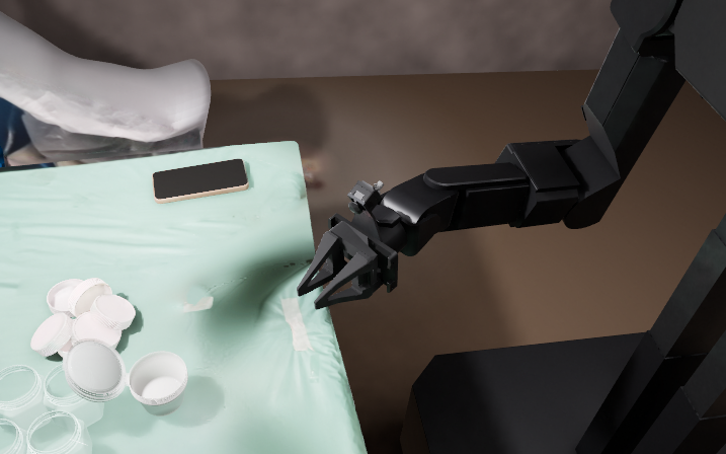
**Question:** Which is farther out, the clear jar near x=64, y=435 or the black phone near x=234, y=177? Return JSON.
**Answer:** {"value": "black phone"}

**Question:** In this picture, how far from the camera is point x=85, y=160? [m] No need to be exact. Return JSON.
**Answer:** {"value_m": 1.2}

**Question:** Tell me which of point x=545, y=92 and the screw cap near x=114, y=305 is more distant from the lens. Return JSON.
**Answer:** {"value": "point x=545, y=92"}

